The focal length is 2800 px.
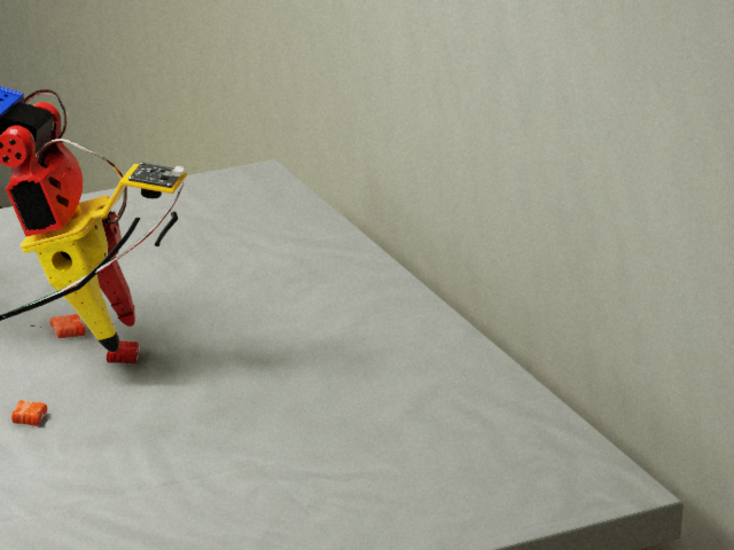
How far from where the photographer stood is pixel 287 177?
2.31 meters

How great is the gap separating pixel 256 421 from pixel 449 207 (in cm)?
37.1

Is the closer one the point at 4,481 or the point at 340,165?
the point at 4,481

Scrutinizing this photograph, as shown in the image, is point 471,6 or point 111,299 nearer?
point 111,299

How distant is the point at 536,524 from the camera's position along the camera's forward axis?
1.82 meters

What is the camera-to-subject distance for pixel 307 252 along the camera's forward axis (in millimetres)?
2177

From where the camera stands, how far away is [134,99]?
281.8cm

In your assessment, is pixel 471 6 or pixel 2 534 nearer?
pixel 2 534

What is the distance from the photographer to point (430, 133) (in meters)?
2.24

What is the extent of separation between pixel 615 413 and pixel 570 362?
0.216 feet

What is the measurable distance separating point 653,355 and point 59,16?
116.1cm

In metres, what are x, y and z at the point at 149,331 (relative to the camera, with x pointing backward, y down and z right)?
(-2.051, 0.042, -0.159)

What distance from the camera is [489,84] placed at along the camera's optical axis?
2140 millimetres

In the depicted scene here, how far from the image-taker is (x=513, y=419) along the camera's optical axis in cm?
194.2

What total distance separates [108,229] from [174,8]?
2.447 ft

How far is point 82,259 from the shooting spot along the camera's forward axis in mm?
1929

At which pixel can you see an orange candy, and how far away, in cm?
(30, 414), 191.6 cm

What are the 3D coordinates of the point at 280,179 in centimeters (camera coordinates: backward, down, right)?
(-230.2, -7.9, -7.1)
